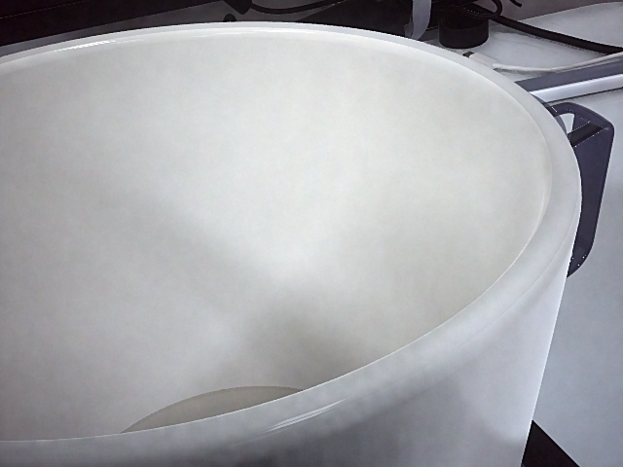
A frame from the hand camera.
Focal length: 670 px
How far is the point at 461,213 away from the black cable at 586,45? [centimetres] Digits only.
42.0
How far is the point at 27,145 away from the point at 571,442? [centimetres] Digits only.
21.2
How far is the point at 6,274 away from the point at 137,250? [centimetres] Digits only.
2.3
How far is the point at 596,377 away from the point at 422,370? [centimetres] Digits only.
24.4
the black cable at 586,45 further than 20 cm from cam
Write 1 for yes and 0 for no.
1
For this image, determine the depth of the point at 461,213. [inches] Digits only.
3.6
